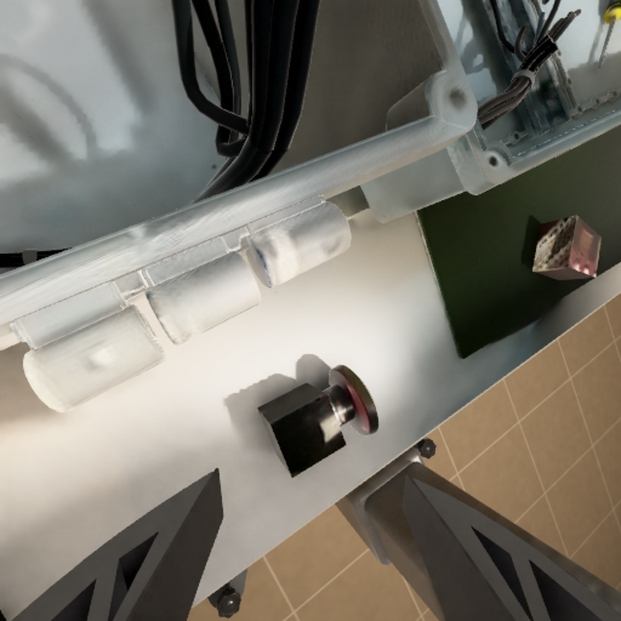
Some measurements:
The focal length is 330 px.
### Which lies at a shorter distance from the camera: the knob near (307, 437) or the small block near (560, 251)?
The closer one is the knob.

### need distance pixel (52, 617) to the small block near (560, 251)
I'd say 28.7 centimeters.

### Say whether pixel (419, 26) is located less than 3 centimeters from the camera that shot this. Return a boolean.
false

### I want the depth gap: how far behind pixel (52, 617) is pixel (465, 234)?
Approximately 17.3 centimeters.

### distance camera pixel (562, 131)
22.0 centimeters, roughly.

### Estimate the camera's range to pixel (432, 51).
Maybe 6.8 centimeters.

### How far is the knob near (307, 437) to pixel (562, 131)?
Straight line: 25.4 centimeters.

